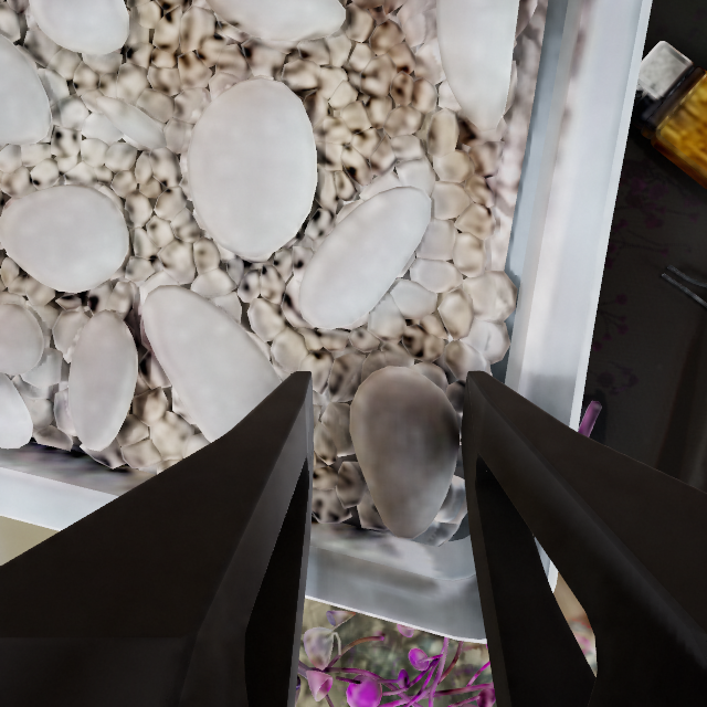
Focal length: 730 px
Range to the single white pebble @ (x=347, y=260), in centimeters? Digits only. 12.7
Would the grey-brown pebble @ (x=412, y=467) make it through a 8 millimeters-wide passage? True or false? false
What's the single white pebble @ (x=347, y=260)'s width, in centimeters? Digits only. 1.5
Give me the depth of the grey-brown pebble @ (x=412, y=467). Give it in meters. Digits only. 0.123
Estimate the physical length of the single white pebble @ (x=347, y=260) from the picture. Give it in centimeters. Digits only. 3.0
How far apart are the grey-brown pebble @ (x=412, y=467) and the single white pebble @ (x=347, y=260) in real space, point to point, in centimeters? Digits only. 3.7
